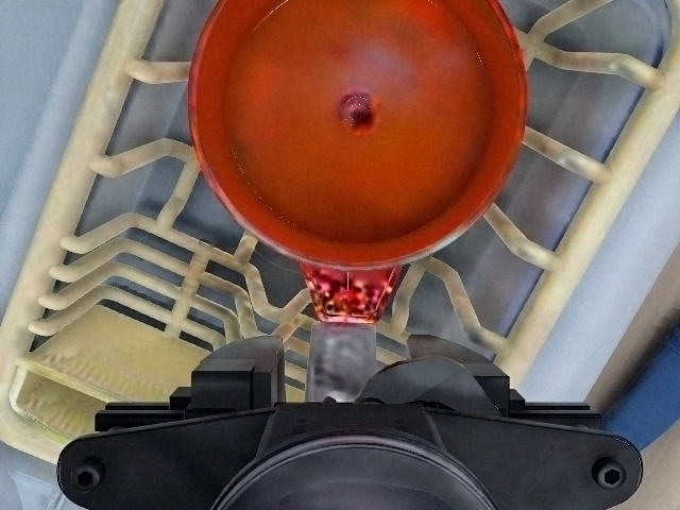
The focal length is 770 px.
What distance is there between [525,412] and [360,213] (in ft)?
0.31

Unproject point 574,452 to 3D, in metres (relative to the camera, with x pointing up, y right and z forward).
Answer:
(-0.035, 0.041, 0.135)

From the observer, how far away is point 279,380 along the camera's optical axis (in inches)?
6.66

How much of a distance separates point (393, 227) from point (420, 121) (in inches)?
1.28

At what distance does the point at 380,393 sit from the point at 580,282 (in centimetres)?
8.6

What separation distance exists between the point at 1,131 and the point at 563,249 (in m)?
0.18

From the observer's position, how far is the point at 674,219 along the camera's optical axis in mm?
202

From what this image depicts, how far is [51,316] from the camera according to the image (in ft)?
0.69

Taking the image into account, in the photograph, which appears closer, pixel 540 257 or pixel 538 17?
pixel 540 257

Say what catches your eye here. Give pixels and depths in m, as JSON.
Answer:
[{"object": "pale yellow dish rack", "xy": [32, 422], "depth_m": 0.209}]

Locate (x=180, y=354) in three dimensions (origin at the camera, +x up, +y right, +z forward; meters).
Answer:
(-0.030, -0.049, 0.237)

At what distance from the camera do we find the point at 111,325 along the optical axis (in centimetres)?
23.4

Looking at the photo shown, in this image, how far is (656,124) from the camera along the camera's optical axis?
0.19m

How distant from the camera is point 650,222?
20.2cm

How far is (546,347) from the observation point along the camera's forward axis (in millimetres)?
211

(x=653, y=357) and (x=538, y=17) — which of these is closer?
(x=538, y=17)

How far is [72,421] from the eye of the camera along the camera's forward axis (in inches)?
8.50

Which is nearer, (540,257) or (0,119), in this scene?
(540,257)
